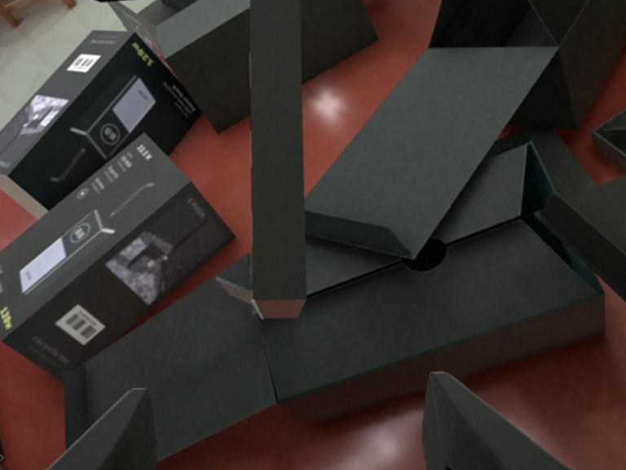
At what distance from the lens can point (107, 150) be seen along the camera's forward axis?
2.052ft

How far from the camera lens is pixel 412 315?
1.174 ft

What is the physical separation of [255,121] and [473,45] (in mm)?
401

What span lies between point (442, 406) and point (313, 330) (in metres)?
0.274

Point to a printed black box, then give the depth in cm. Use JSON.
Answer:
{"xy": [47, 318], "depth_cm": 49.9}

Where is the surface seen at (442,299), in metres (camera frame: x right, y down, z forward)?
(0.066, 0.033, 0.355)

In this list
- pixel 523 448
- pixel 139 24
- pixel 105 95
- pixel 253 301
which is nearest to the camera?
pixel 523 448

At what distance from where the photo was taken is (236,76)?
2.042ft

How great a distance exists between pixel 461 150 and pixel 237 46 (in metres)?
0.288

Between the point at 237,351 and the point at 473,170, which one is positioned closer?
the point at 473,170

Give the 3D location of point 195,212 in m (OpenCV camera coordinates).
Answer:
(-0.090, -0.017, 0.524)

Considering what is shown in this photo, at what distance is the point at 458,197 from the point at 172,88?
38.2 cm

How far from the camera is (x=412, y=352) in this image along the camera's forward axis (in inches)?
13.90

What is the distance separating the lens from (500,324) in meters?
0.343

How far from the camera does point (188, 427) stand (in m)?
0.406

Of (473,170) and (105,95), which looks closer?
(473,170)

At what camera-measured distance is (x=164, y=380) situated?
1.420ft

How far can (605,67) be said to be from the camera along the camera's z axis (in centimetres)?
47.5
